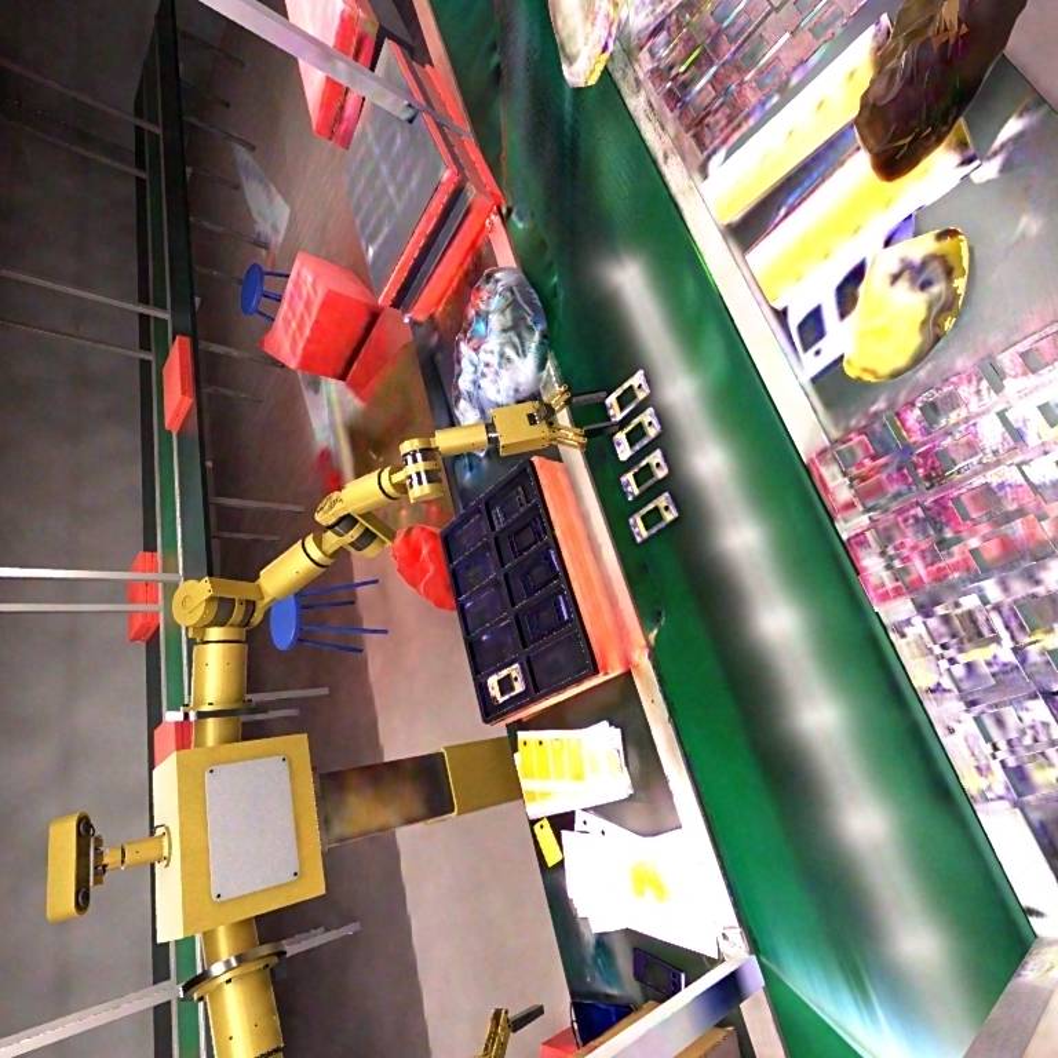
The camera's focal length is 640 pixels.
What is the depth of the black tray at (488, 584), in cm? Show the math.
Actual size ≈ 45.7 cm
Opposite edges: (483, 494), (549, 702)
Apparent size = √((549 - 483)² + (702 - 494)²) = 218 px
Distance from the camera = focal length · actual size / apparent size = 640 · 45.7 / 218 = 134.2 cm
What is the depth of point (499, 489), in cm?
134.2
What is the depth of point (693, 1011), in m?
0.837
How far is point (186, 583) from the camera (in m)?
1.310
